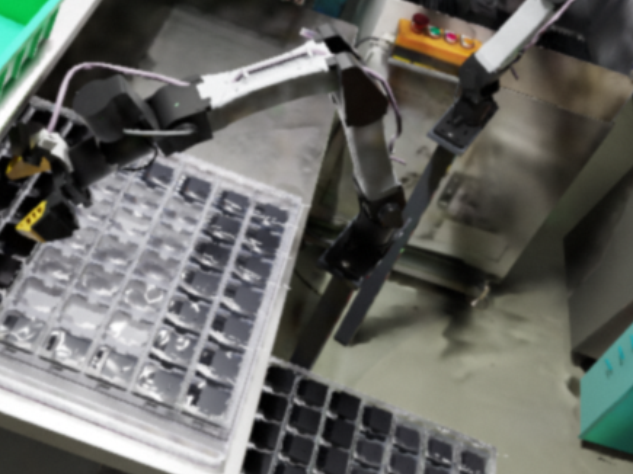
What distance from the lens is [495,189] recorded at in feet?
7.75

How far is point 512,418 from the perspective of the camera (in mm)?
2426

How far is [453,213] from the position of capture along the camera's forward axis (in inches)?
95.98

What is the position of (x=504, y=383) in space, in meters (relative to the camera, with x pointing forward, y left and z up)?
(2.494, -0.500, -0.386)

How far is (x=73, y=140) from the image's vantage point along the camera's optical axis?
4.445ft

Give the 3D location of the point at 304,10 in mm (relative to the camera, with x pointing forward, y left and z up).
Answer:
(1951, 26, 508)

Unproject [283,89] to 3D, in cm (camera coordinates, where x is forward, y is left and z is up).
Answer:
(114.3, 4.4, 19.3)

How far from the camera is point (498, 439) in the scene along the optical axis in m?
2.37

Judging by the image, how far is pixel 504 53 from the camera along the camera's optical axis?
1697mm

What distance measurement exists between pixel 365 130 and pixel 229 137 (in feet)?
1.35

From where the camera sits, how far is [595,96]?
2117mm

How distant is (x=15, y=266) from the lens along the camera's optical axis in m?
1.17

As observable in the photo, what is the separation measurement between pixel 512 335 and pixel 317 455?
46.08 inches

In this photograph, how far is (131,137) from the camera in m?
1.12
